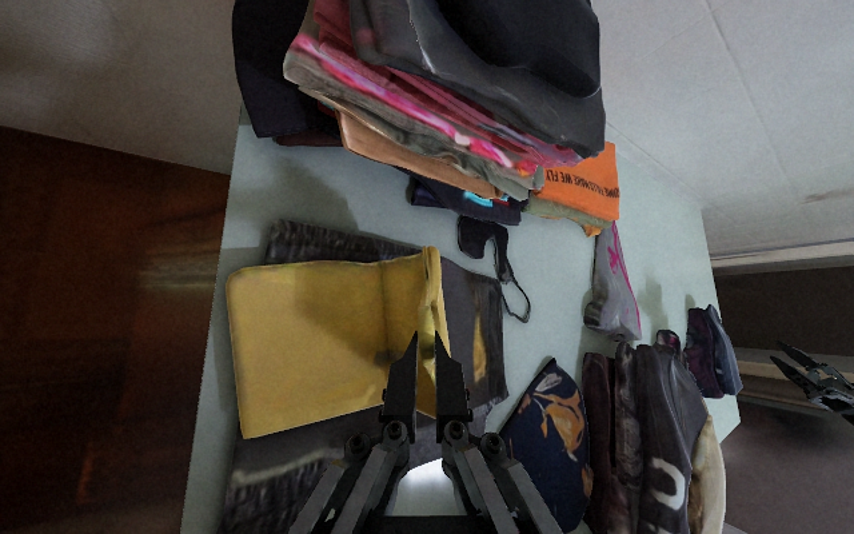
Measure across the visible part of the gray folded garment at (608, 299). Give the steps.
Real size ≈ 23.6 cm
Edge pixels: (599, 233), (614, 340)
Size in pixels = √((614 − 599)² + (340 − 233)²) = 108 px
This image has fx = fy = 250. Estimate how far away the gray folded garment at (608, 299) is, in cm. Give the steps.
Distance from the camera = focal length × real size ÷ size in pixels = 250 × 23.6 ÷ 108 = 54.6 cm
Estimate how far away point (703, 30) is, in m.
0.407
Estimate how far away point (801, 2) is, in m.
0.369
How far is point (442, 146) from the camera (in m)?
0.246
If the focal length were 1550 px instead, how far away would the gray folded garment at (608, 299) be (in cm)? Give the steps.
Distance from the camera = focal length × real size ÷ size in pixels = 1550 × 23.6 ÷ 108 = 338.7 cm
